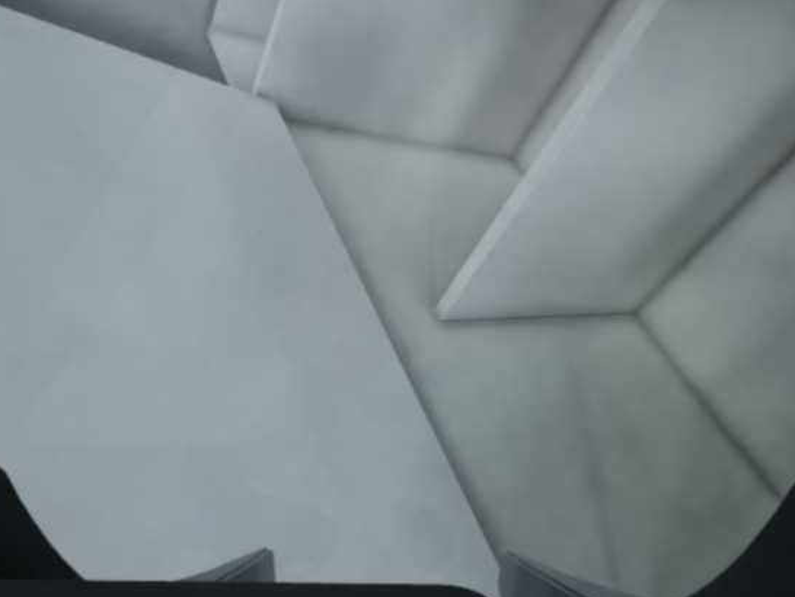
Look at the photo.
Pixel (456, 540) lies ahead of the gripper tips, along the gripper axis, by 10 cm.
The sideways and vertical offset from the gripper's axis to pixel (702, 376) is 27 cm right and 16 cm down.
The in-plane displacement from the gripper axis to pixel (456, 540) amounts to 3 cm right and 11 cm down.
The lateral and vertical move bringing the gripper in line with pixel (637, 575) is 14 cm right and 17 cm down.
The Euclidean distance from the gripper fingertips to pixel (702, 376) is 45 cm.
